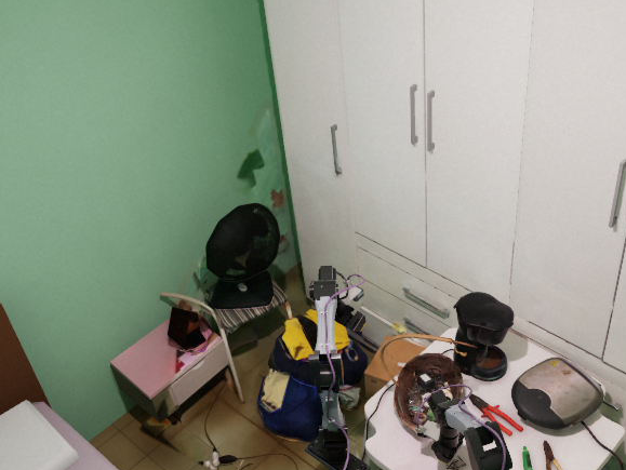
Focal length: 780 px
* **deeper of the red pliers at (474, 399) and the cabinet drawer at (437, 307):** The cabinet drawer
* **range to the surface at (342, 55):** 2.78 metres
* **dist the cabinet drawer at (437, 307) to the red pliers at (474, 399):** 0.56 metres
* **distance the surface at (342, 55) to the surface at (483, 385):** 1.26 metres
